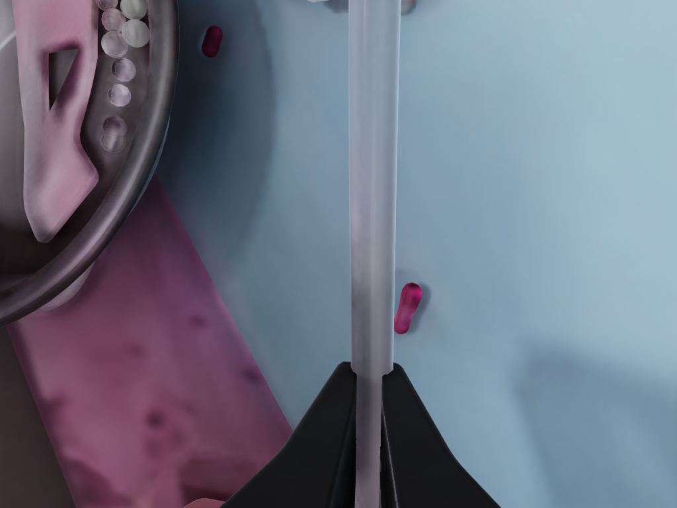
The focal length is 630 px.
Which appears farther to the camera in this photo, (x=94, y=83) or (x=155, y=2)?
(x=94, y=83)

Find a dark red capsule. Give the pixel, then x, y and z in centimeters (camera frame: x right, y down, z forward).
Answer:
(212,42), at (-3.9, -6.5, 19.3)

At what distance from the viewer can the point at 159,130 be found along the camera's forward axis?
16.0 cm

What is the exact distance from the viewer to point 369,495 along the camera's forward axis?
10.7 centimetres

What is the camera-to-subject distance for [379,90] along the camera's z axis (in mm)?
85

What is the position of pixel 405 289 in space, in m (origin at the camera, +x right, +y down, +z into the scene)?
(0.018, 0.009, 0.166)

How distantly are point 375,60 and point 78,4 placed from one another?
0.163m

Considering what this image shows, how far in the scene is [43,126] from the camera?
0.209 meters

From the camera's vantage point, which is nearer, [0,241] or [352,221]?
[352,221]

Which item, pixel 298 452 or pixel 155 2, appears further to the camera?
pixel 155 2

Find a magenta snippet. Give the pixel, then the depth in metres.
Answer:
(401, 320), 0.168 metres

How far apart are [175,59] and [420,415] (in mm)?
117

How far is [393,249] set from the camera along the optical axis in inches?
3.74

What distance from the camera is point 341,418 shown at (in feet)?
0.276

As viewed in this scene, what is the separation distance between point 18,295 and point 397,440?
129mm

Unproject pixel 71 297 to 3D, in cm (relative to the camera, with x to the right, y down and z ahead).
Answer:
(-9.8, 1.6, 22.9)

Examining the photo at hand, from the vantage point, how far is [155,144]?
0.524 feet

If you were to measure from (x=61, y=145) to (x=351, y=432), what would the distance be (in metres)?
0.163

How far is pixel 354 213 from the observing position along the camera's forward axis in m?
0.092
